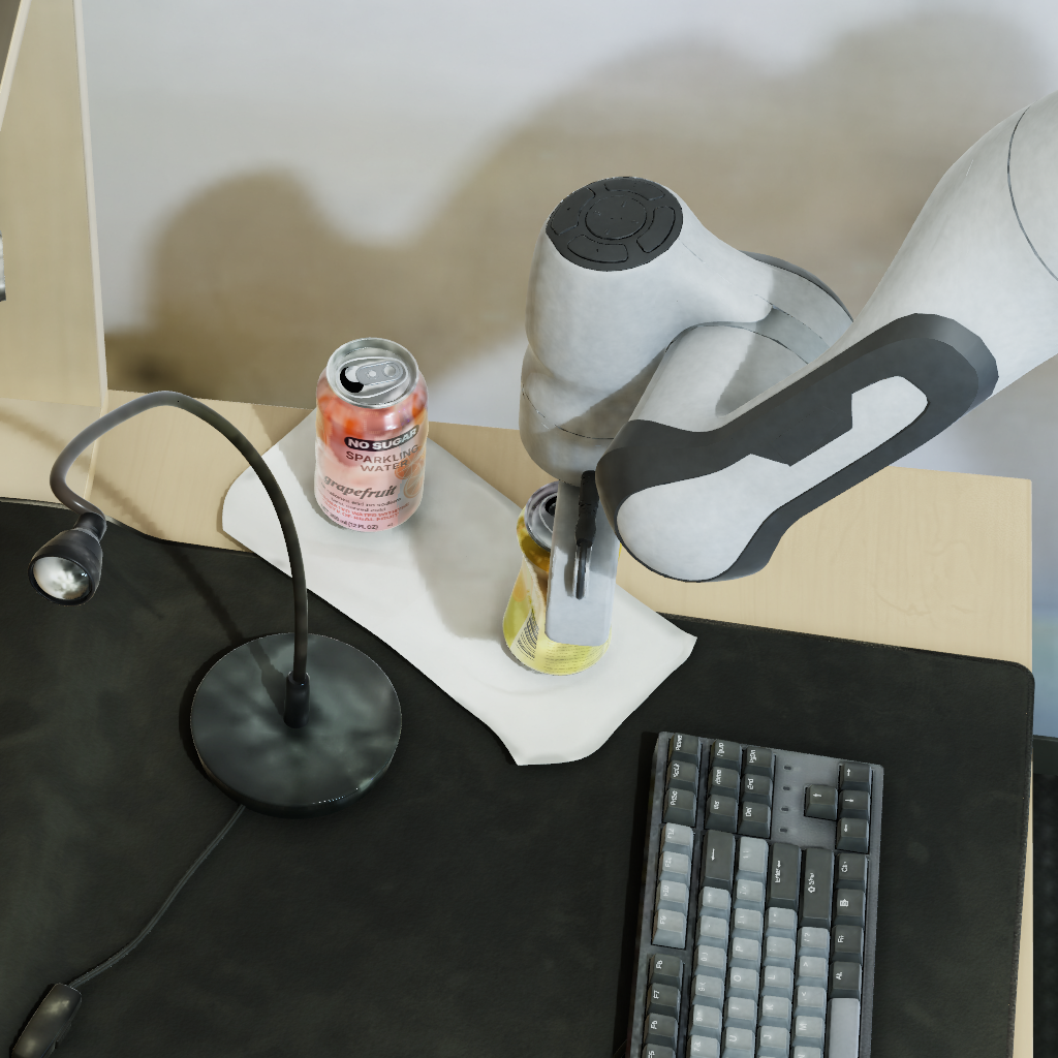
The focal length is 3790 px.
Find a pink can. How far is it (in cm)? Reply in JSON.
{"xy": [369, 446], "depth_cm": 222.5}
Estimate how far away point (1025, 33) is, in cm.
250.7
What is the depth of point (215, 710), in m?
2.19
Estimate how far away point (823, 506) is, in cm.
233.7
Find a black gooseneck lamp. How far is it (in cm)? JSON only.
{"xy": [270, 734], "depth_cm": 218.2}
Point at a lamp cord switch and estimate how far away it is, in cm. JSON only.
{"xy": [33, 1043], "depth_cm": 204.9}
